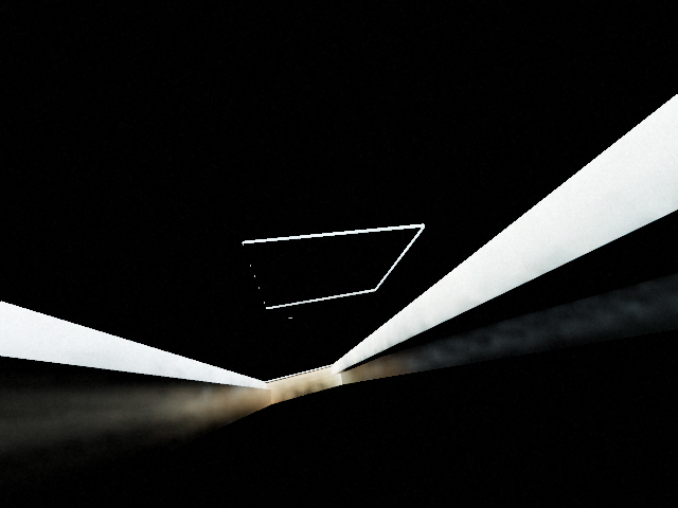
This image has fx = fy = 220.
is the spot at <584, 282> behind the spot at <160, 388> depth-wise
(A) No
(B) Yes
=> A
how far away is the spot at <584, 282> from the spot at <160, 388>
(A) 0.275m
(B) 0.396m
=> B
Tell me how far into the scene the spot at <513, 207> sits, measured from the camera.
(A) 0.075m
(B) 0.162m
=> B
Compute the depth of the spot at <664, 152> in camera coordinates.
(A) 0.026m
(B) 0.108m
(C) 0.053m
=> B
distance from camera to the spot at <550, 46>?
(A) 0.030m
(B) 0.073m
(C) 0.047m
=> B
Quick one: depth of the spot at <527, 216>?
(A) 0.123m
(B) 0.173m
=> B
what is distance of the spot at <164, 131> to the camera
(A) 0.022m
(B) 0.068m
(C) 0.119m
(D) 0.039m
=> B
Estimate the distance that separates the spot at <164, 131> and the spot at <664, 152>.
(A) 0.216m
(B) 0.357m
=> A
